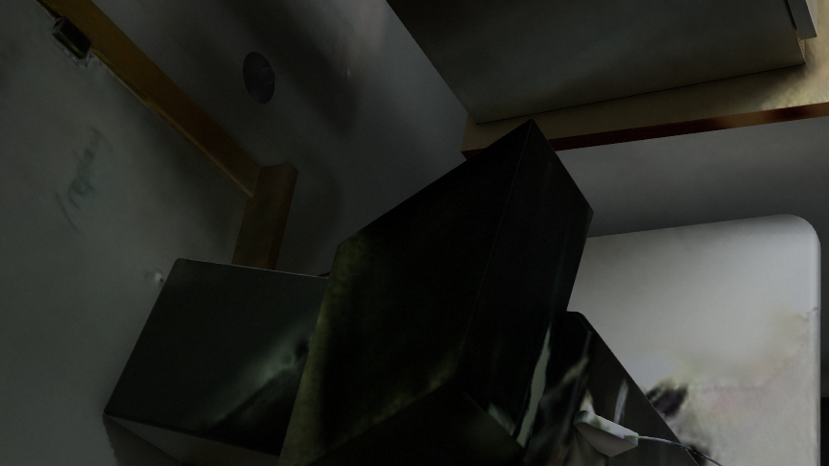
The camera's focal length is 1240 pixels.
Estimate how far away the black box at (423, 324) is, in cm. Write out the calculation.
Real size: about 23.5 cm
Edge pixels: (323, 296), (552, 360)
Size in the image = sqrt((552 - 323)^2 + (360 - 296)^2) = 238 px
Depth = focal length * real size / size in the image = 1240 * 23.5 / 238 = 122.4 cm
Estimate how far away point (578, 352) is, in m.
1.236
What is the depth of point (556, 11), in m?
1.507
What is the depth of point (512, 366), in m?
1.169
